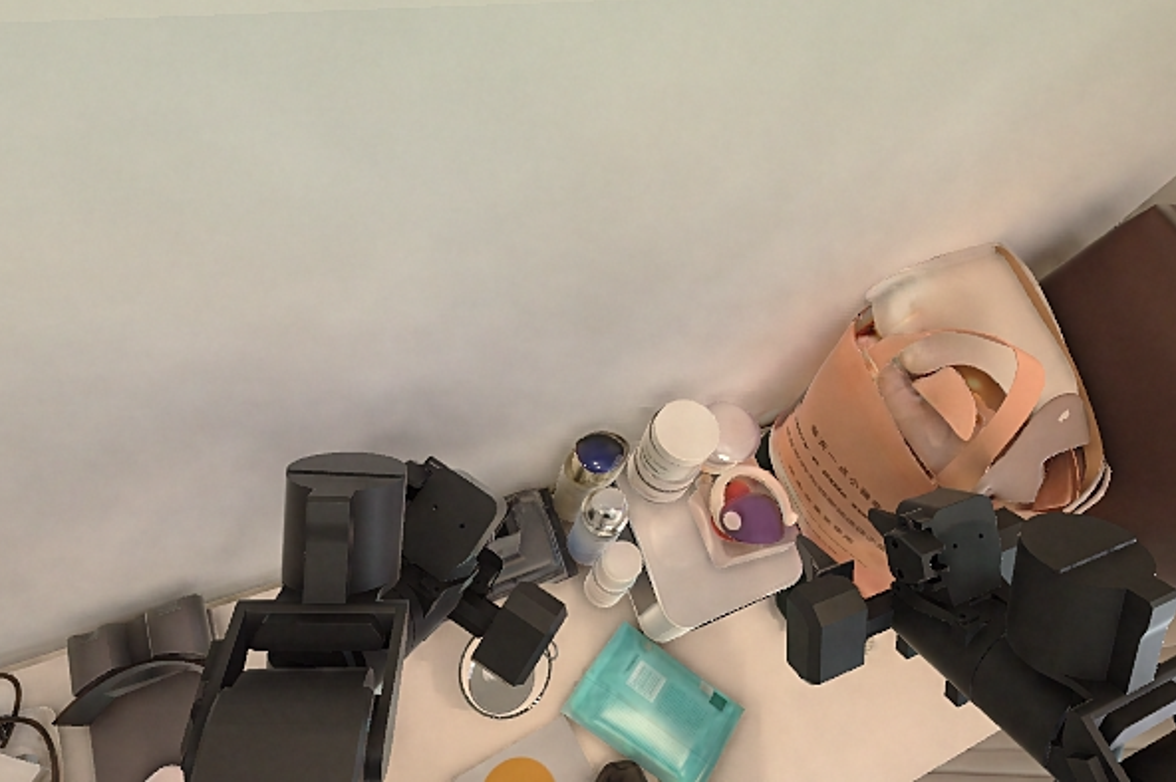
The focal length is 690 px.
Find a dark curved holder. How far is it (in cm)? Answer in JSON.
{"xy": [76, 713], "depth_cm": 55.1}
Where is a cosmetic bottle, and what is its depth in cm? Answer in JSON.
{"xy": [598, 519], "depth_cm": 63.8}
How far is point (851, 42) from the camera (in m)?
0.331
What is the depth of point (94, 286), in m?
0.284
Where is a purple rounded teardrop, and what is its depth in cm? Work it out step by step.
Position in the image: (737, 521)
Edges: (716, 480), (784, 531)
Apparent size = √((784 - 716)² + (531 - 480)²) = 85 px
True size ≈ 8.1 cm
Depth = focal length · true size / apparent size = 690 · 8.1 / 85 = 65.8 cm
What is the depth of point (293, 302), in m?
0.340
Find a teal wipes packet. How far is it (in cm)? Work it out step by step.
Position in the image: (664, 725)
Edges: (590, 665), (721, 756)
Apparent size = √((721 - 590)² + (756 - 665)²) = 160 px
True size ≈ 15.4 cm
Depth = focal length · true size / apparent size = 690 · 15.4 / 160 = 66.4 cm
